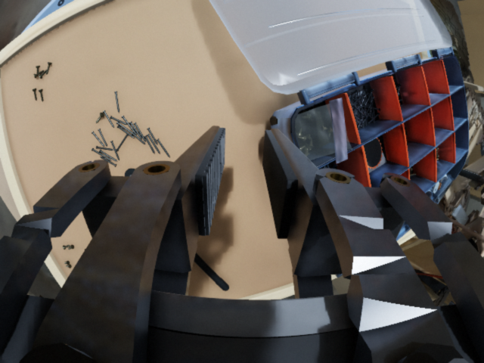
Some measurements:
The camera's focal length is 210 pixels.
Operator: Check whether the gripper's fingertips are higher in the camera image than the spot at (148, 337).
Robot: Yes.
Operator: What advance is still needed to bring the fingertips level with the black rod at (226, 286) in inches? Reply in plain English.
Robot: Close to 1.7 inches.
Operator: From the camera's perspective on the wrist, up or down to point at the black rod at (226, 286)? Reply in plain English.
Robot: Should be down.
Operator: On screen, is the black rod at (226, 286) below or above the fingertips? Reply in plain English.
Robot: The black rod at (226, 286) appears below the fingertips in the picture.
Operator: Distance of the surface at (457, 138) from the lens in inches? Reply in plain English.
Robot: About 8.1 inches from the camera.
